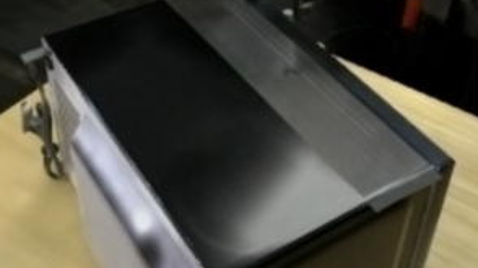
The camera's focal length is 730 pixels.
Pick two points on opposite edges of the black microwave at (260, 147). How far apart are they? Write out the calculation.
Real size ≈ 38.7 cm
Edge pixels: (89, 247), (367, 86)
Apparent size = √((367 − 89)² + (247 − 86)²) = 321 px
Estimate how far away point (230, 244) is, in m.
0.679
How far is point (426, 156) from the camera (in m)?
0.787
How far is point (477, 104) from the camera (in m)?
1.939
